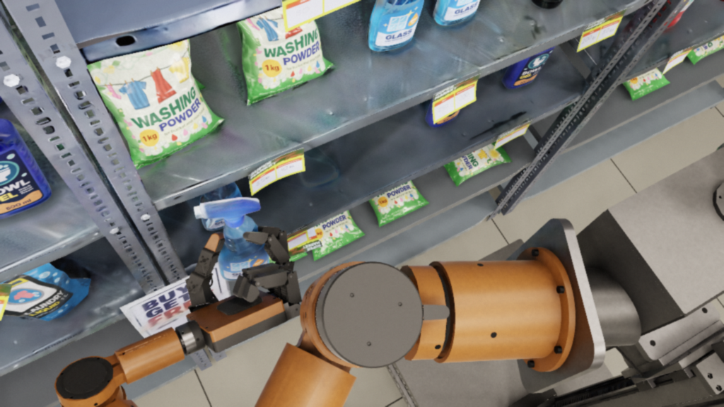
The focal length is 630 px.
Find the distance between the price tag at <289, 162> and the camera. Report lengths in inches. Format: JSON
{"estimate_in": 42.1}
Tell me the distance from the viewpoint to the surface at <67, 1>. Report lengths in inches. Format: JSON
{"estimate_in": 25.2}
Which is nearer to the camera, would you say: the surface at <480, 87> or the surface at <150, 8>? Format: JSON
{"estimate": "surface at <150, 8>"}
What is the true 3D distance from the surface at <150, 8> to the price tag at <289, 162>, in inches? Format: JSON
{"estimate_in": 17.7}
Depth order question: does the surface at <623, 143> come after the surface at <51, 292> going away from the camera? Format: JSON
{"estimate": true}
